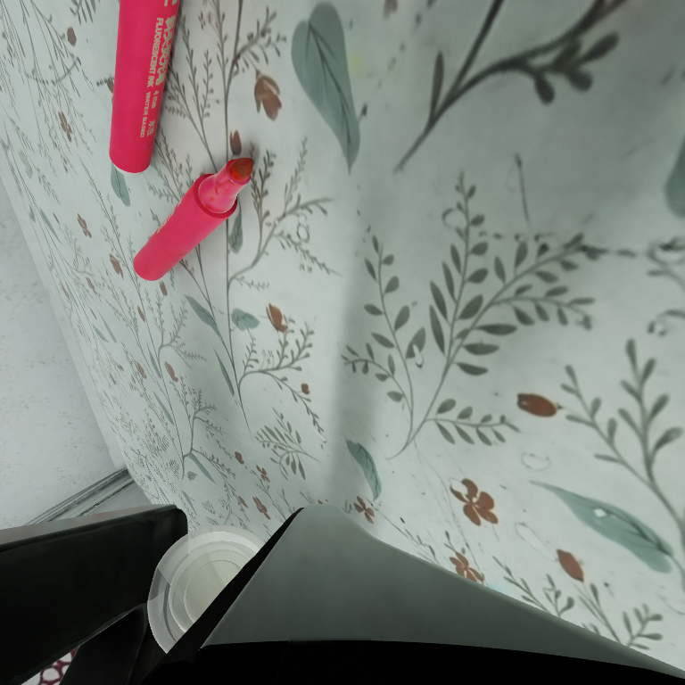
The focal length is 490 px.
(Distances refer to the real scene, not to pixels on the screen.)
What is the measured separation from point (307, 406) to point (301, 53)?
12.6 cm

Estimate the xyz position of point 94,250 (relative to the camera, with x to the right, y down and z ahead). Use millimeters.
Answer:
(-164, -61, 325)

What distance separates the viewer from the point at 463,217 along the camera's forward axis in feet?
0.344

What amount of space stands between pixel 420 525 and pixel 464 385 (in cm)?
7.4

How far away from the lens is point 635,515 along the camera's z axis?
0.108m

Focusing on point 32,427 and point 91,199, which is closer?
point 91,199

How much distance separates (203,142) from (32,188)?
282 millimetres

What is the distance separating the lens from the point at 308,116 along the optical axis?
125mm

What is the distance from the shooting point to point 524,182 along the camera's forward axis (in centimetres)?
9.2

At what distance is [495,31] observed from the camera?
0.274 feet

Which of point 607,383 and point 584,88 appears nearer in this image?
point 584,88

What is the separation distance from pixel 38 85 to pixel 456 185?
0.856ft

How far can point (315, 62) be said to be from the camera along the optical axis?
0.115 metres

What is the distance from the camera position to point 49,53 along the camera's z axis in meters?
0.228

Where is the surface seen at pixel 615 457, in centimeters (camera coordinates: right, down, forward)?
(5.8, 2.4, 10.4)

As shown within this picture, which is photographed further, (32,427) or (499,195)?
(32,427)

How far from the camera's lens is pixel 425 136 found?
0.103 m

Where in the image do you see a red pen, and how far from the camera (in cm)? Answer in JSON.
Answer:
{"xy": [144, 28], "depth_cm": 13.8}
